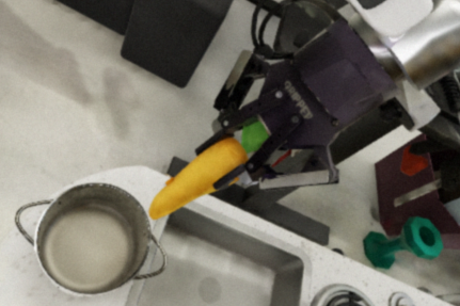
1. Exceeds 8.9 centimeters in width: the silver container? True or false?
true
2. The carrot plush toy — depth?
34.6 centimeters
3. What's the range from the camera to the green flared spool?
118.3 centimeters
